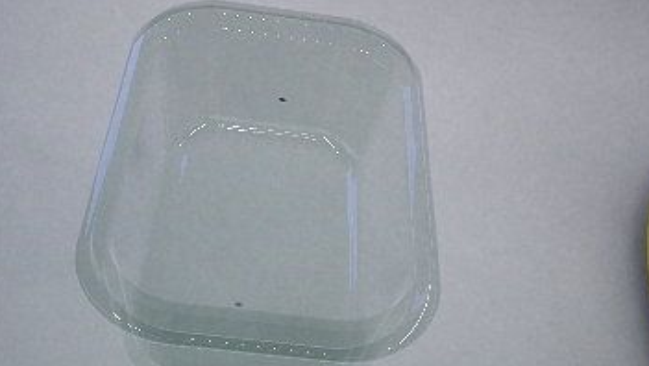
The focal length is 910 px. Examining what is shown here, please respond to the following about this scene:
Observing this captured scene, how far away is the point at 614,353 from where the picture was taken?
305 mm

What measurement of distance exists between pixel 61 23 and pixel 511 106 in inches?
7.59

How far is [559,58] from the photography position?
1.373ft

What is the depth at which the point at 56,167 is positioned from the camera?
0.323 meters

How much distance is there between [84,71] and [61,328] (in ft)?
0.403

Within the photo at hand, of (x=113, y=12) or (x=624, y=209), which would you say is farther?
(x=113, y=12)

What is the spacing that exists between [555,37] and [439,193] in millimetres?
129

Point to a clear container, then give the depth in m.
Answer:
(208, 183), 0.323 m

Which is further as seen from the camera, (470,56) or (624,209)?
(470,56)

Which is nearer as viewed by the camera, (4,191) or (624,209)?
(4,191)

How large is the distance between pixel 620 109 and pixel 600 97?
11 mm

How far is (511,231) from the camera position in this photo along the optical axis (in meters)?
0.336

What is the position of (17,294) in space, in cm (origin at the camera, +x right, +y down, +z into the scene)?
(-9.6, 3.5, 28.4)

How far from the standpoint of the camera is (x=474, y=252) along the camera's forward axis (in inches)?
12.85

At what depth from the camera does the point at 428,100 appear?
38.2 centimetres

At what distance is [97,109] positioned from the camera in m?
0.347

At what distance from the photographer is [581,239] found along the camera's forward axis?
339 mm

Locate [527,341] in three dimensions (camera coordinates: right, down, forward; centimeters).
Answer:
(6.7, 5.2, 30.3)
